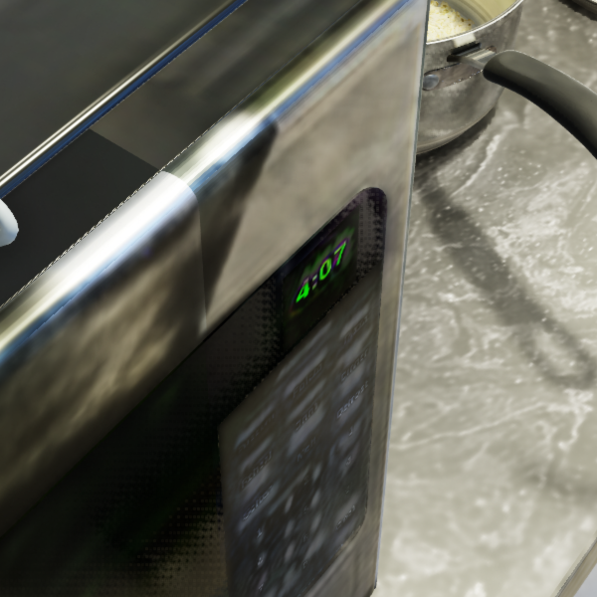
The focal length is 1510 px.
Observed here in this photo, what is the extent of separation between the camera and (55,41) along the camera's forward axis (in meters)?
0.393

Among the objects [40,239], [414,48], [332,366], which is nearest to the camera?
[40,239]

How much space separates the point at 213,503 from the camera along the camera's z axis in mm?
458

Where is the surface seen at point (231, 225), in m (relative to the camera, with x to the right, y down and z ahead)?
(-0.017, -0.018, 0.380)

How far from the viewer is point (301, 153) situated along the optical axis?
394 mm

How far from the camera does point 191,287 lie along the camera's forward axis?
37.9cm

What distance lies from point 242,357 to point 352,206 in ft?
0.180

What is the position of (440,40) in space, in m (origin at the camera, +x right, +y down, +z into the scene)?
(0.072, -0.132, 0.768)

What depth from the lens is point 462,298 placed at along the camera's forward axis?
2.590 feet

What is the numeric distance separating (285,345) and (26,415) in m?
0.117

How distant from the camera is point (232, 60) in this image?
1.273 feet

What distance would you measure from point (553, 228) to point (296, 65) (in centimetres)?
45.9

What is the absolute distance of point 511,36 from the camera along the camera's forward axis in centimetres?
82.5

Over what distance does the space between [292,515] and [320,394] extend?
0.056m

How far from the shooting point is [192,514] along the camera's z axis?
0.449 m

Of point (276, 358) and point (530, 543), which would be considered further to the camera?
point (530, 543)

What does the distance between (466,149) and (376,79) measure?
0.458 metres

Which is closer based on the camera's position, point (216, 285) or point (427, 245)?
point (216, 285)

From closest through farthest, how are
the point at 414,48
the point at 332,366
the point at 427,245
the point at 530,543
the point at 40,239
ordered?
the point at 40,239 < the point at 414,48 < the point at 332,366 < the point at 530,543 < the point at 427,245

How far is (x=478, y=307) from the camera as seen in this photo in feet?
2.578

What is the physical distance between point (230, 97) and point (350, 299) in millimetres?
108

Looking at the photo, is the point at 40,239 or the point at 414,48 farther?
the point at 414,48

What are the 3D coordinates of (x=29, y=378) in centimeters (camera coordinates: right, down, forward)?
(-6.0, 1.8, 33.6)
